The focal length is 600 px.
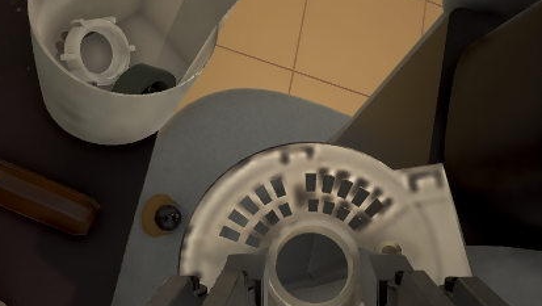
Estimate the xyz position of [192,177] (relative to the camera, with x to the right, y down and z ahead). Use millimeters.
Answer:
(-120, 38, 934)

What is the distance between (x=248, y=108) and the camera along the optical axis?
39.28 inches

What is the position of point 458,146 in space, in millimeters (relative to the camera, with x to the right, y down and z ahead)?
(104, -4, 331)

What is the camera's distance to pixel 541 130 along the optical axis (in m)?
0.270

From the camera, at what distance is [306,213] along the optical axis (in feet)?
0.795

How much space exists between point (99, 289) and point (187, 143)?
55.2 cm

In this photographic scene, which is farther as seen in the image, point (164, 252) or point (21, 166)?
point (164, 252)

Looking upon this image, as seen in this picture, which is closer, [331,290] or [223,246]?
[223,246]

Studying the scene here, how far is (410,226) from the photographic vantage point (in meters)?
0.240

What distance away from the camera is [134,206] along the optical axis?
16.74 inches

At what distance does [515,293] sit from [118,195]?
266 mm

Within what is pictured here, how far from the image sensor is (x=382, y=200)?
243mm

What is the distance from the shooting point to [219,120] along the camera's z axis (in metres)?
0.974

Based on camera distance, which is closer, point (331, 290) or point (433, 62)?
point (433, 62)

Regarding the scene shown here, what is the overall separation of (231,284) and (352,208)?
4.18 inches

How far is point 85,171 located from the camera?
41.9 centimetres

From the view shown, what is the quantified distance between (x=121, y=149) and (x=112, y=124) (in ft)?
0.213
